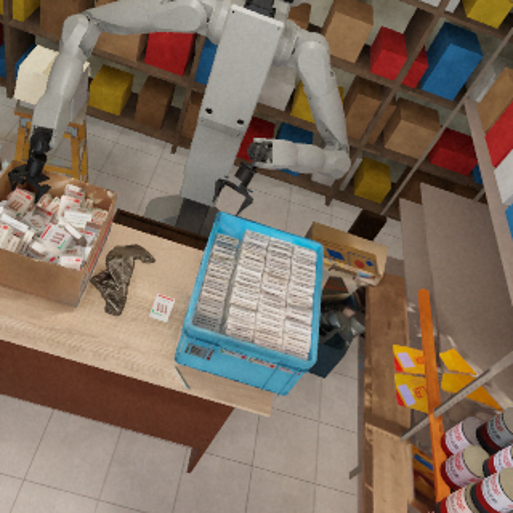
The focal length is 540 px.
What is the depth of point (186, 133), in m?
3.693
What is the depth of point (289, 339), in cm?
175.7
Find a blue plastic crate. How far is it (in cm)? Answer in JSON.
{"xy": [230, 308], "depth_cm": 177.1}
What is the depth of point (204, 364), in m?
1.814
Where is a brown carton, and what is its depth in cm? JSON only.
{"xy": [351, 247], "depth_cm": 276.1}
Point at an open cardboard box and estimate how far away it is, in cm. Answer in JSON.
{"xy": [40, 281], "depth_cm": 177.1}
